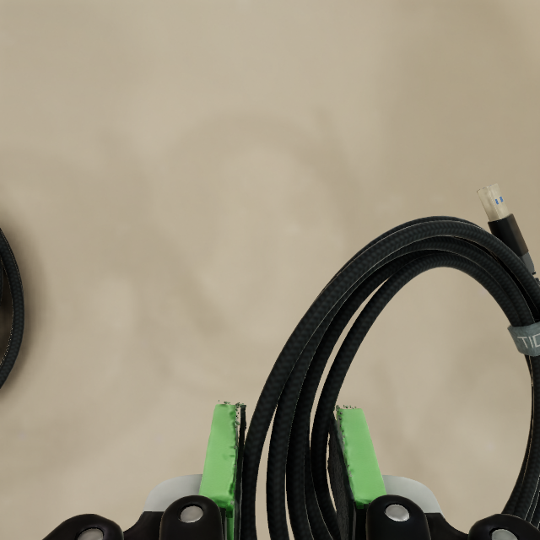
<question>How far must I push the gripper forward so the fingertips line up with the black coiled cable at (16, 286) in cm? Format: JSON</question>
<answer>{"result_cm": 8.0}</answer>
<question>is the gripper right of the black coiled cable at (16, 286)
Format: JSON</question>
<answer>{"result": true}</answer>
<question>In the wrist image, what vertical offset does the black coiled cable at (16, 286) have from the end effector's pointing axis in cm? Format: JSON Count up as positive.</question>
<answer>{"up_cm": 2.0}</answer>
